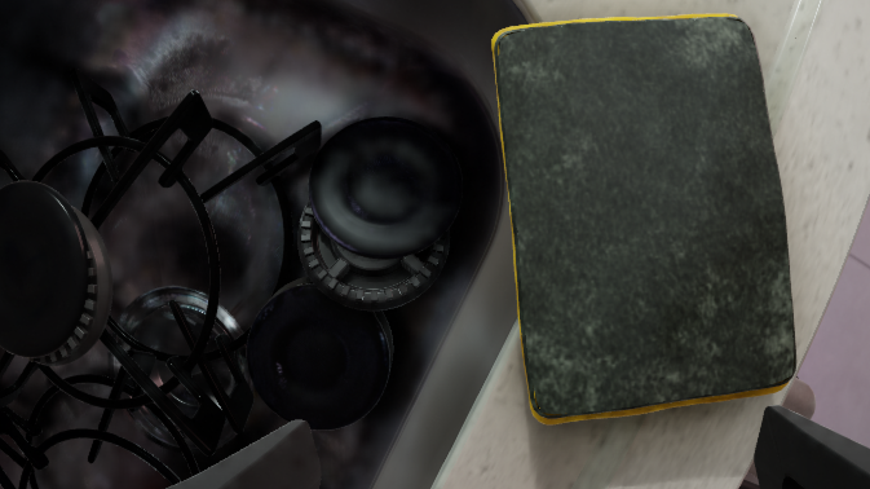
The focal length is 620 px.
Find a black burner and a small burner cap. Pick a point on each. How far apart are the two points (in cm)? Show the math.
Black burner: at (370, 282), depth ≈ 28.6 cm
Small burner cap: at (295, 365), depth ≈ 28.8 cm
Offset across the image ≈ 5.7 cm
Depth offset = 28.8 - 28.6 = 0.2 cm
Distance = √(offset across the image² + depth offset²) = √(5.7² + 0.2²) = 5.7 cm
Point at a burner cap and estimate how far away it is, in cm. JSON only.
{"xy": [5, 269], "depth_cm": 20.4}
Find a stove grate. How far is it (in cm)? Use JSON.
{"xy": [191, 123], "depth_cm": 23.7}
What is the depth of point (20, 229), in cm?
20.5
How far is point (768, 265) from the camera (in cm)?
16.0
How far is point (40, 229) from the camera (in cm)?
20.4
